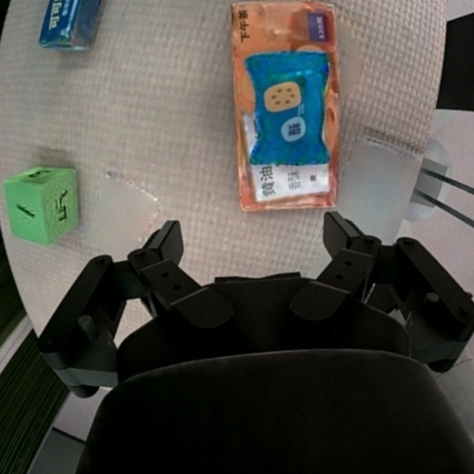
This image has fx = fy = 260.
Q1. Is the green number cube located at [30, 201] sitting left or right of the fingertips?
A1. left

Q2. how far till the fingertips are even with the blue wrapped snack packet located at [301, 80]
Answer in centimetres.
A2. About 7.0cm along the axis.

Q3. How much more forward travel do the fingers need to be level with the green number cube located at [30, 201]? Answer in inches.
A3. That'd be 2.3in.

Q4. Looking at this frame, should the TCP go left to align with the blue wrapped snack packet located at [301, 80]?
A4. nope

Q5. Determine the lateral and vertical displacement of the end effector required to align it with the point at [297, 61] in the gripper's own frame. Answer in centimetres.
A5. Shift 4.1cm to the right and 11.6cm up.

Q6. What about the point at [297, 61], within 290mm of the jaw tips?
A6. yep

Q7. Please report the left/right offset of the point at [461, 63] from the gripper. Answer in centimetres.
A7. Approximately 35.4cm to the right.

